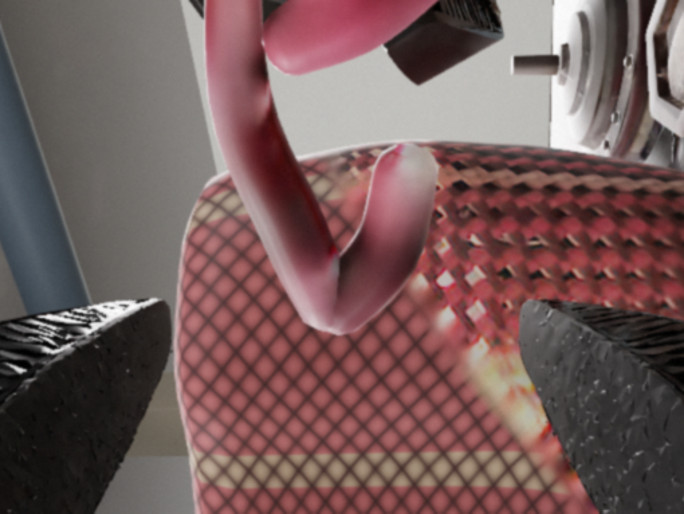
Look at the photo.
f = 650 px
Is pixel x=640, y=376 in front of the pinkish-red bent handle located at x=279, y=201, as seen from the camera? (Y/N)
Y
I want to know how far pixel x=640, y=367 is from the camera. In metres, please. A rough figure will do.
0.08 metres
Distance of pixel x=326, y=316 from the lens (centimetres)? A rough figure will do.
17 centimetres
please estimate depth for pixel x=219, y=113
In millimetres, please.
142 millimetres
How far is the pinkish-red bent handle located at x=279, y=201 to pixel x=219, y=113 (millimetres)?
25 millimetres
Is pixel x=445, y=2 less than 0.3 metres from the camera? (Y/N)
Y
